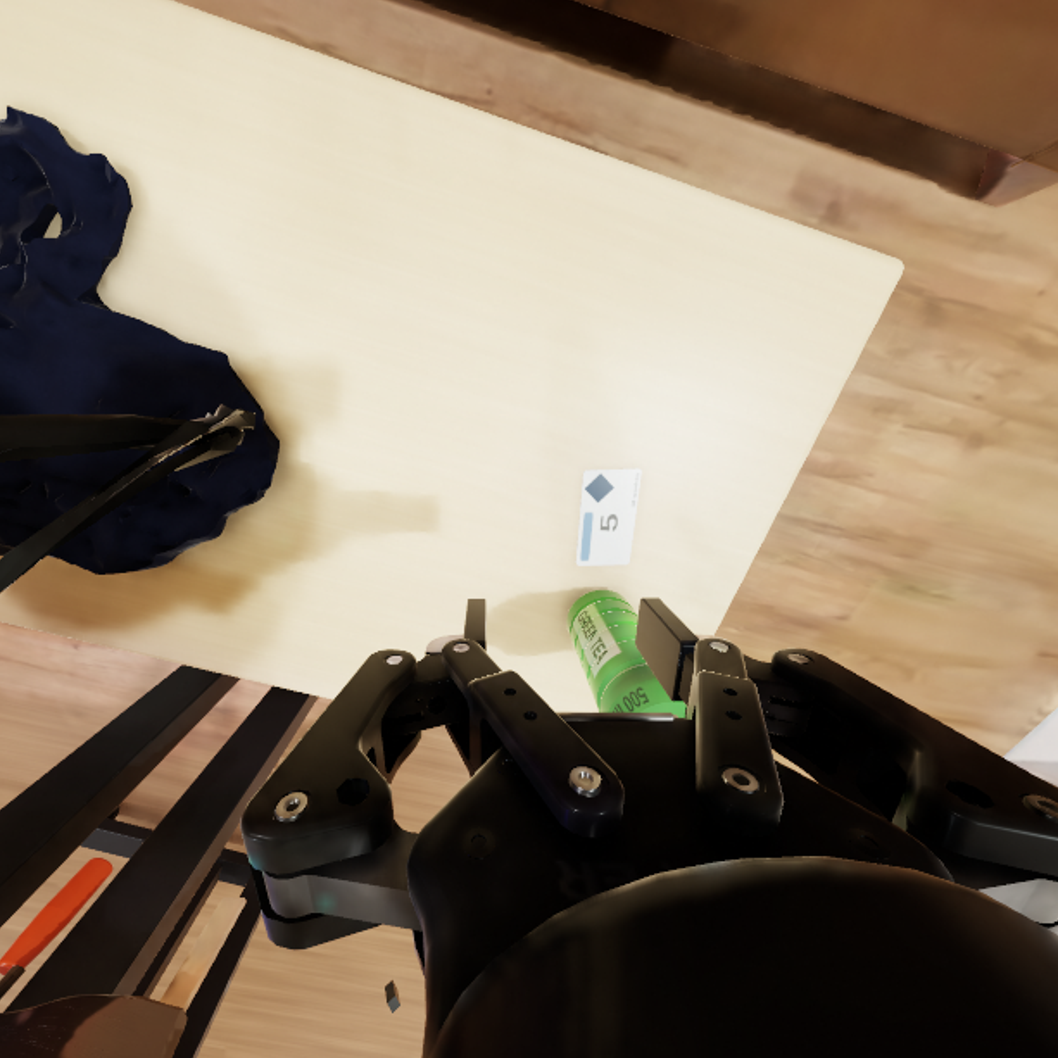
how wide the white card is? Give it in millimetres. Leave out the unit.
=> 48
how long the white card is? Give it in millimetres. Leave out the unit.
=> 84
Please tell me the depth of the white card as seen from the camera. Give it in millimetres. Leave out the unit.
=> 359
